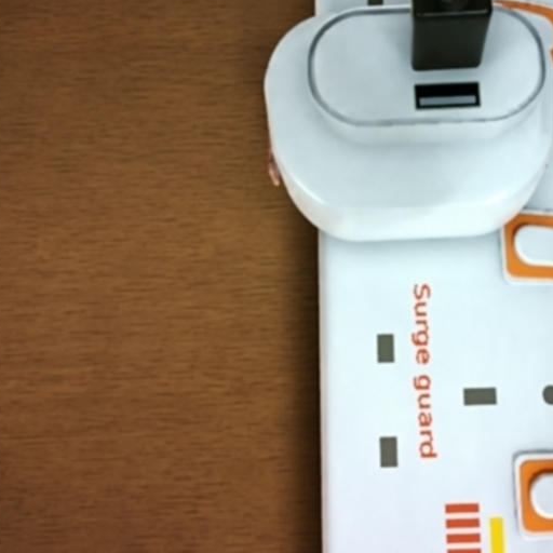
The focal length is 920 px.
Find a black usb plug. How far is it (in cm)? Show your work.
Pixel: (433, 31)
Edges: (410, 18), (491, 18)
Size in pixels = 491 - 410 = 81 px
Real size ≈ 1.4 cm
Distance from the camera = focal length * real size / size in pixels = 920 * 1.4 / 81 = 15.9 cm
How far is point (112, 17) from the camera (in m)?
0.250
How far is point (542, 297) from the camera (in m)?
0.206
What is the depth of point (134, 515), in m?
0.220
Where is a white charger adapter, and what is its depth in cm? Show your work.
Pixel: (374, 175)
Edges: (407, 4), (418, 238)
Size in pixels = sqrt((418 - 407)^2 + (238 - 4)^2) = 234 px
Real size ≈ 4.9 cm
Distance from the camera = focal length * real size / size in pixels = 920 * 4.9 / 234 = 19.3 cm
